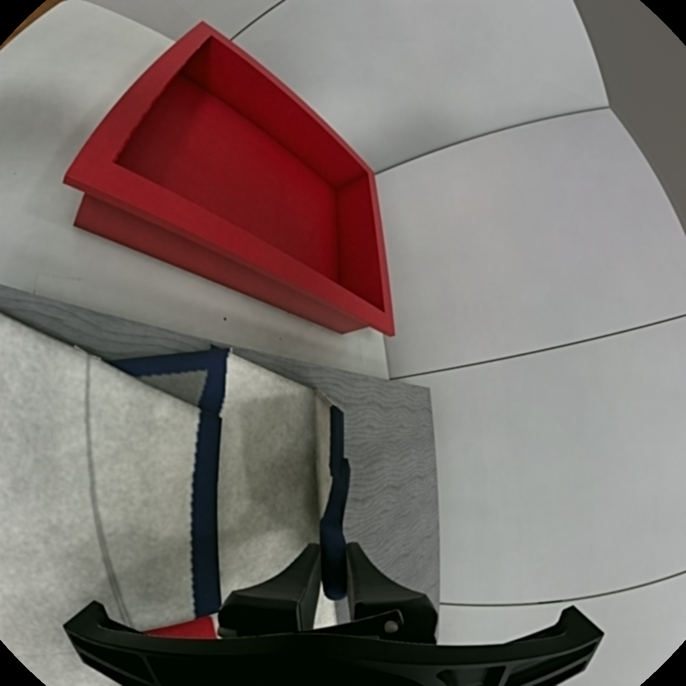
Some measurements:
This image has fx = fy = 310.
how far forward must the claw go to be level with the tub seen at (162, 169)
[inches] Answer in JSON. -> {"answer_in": 2.2}
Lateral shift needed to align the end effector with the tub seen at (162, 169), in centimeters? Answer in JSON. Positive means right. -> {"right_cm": -15.6}
